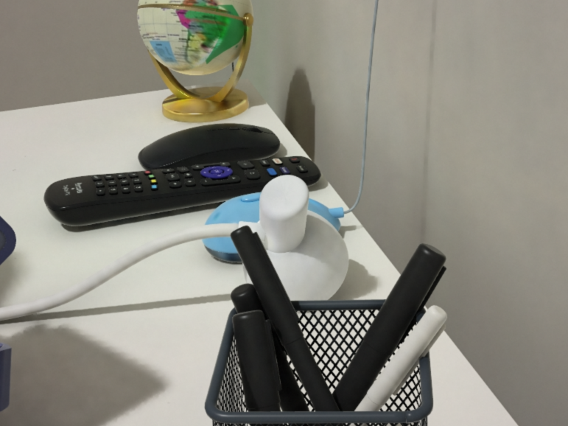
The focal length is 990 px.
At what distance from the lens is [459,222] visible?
2.083 ft

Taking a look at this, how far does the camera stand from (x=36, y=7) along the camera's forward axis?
2.042 meters

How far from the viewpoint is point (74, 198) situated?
0.678 m

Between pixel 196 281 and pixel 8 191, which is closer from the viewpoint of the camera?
pixel 196 281

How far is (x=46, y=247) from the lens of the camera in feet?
2.186

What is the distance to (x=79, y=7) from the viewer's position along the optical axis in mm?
2063

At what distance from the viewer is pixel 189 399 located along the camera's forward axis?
1.627ft

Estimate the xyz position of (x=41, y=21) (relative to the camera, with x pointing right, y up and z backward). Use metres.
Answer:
(-0.500, 0.396, -2.056)

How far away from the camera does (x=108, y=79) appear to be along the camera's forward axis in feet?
7.011

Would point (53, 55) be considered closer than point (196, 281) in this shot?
No

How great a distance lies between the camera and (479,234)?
0.606 m

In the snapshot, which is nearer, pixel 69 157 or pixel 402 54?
pixel 402 54

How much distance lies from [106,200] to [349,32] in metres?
0.257

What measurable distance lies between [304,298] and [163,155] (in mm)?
250

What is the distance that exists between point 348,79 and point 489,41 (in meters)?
0.290

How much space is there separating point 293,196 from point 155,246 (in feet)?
0.272

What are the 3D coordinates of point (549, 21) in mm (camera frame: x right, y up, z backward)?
(128, 92, -477)
